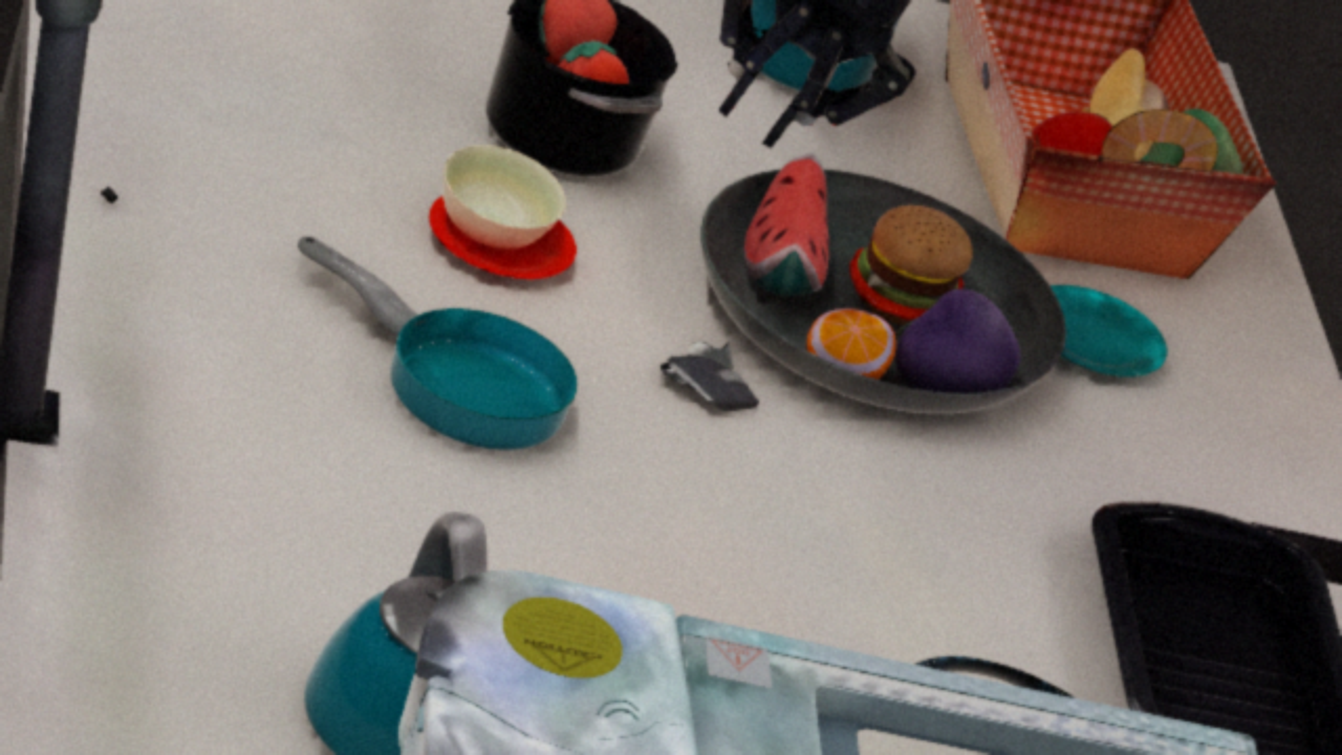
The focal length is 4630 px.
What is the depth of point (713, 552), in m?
2.763
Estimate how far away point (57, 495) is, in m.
2.620
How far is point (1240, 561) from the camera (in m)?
2.901
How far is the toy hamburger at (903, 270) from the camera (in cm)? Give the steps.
True span ≈ 8.0 cm
Edge pixels: (868, 306), (953, 220)
Span in the image = √((953 − 868)² + (306 − 220)²) = 121 px
Depth = focal length × true span / span in the image = 4630 × 8.0 / 121 = 306.1 cm
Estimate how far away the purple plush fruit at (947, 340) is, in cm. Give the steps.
True span ≈ 7.5 cm
Edge pixels: (900, 340), (1016, 340)
Span in the image = 1016 − 900 = 116 px
Depth = focal length × true span / span in the image = 4630 × 7.5 / 116 = 299.4 cm
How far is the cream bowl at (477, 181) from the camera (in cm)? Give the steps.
True span ≈ 7.9 cm
Edge pixels: (442, 169), (553, 224)
Span in the image = √((553 − 442)² + (224 − 169)²) = 124 px
Depth = focal length × true span / span in the image = 4630 × 7.9 / 124 = 295.0 cm
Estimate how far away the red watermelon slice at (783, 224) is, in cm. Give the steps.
True span ≈ 5.1 cm
Edge pixels: (750, 224), (828, 224)
Span in the image = 828 − 750 = 78 px
Depth = focal length × true span / span in the image = 4630 × 5.1 / 78 = 302.7 cm
